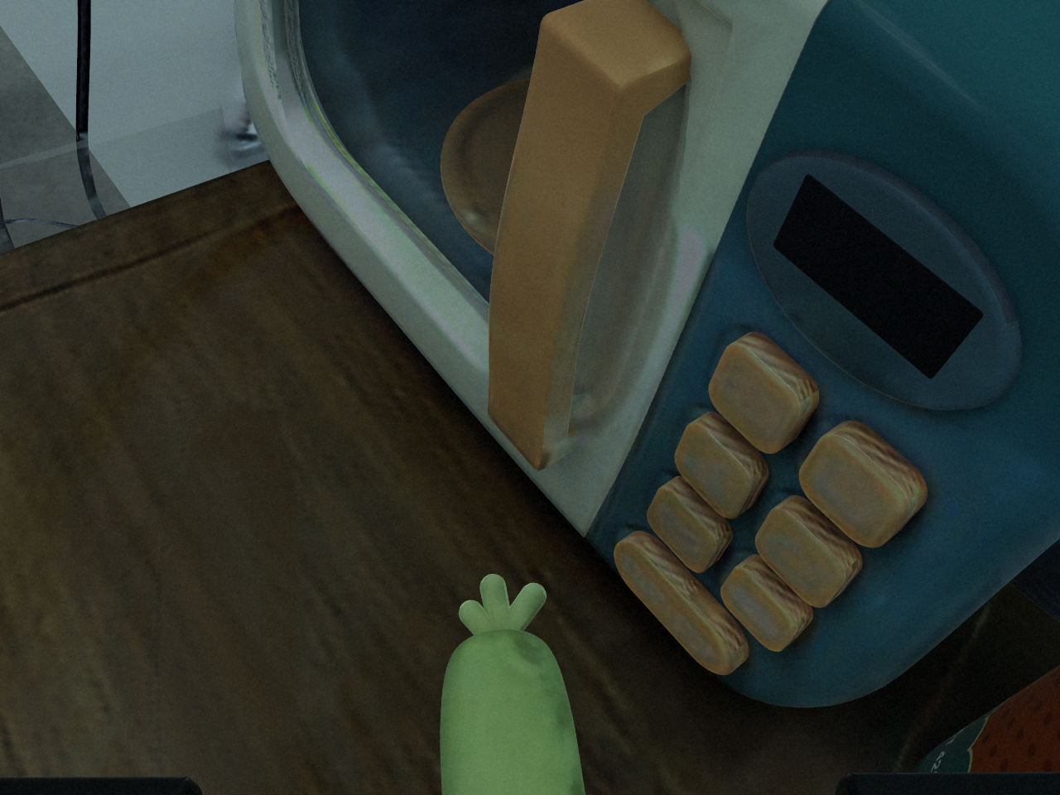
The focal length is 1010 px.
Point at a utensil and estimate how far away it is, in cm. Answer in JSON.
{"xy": [536, 738], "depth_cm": 15.2}
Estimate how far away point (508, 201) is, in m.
0.182
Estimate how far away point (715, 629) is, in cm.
21.4
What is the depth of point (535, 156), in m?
0.172
